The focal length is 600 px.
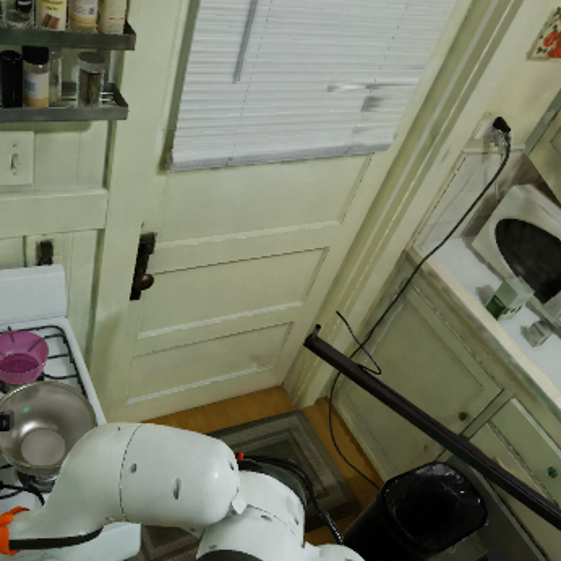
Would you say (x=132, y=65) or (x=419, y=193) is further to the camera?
(x=419, y=193)

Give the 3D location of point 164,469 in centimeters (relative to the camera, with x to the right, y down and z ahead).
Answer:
(-11.9, 19.4, 58.5)

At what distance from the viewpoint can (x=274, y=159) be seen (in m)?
1.575

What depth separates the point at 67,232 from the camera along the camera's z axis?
51.35 inches

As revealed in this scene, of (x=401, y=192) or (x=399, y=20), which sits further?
(x=401, y=192)

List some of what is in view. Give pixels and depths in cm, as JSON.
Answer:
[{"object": "waste bin", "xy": [407, 505], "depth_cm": 189.3}]

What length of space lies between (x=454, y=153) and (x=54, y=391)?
1.280 m

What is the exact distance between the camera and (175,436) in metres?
0.616

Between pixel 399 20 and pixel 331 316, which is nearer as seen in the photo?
pixel 399 20

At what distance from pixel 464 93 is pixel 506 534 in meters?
1.295

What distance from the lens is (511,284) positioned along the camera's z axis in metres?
1.828

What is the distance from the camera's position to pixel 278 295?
6.914 ft

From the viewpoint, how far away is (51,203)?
3.970 feet

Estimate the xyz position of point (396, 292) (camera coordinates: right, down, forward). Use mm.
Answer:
(399, 50, 2133)

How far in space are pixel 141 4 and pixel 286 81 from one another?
1.522ft

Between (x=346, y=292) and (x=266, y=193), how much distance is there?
57.2cm

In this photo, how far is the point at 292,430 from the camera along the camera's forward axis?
95.27 inches

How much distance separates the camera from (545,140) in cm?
189.5
